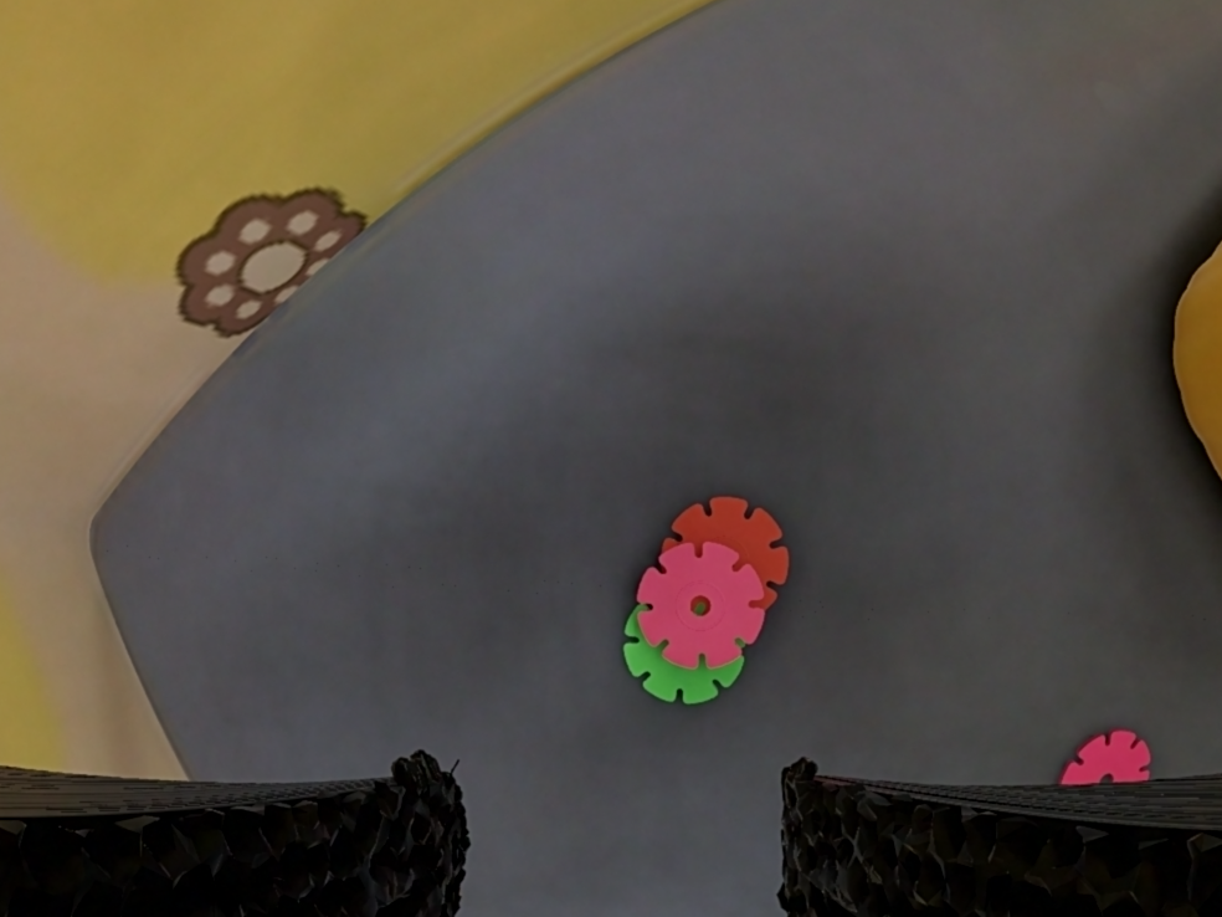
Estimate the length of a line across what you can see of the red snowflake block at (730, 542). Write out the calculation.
Real size ≈ 3.2 cm
Edges: (681, 513), (786, 576)
Apparent size = sqrt((786 - 681)^2 + (576 - 513)^2) = 122 px
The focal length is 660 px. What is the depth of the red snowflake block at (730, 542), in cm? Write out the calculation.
Depth = focal length * real size / apparent size = 660 * 3.2 / 122 = 17.3 cm
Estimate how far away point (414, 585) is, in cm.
19.4
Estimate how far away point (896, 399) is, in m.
0.163
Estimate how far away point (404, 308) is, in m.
0.189
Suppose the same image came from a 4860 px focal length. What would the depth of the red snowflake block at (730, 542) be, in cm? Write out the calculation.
Depth = focal length * real size / apparent size = 4860 * 3.2 / 122 = 127.5 cm
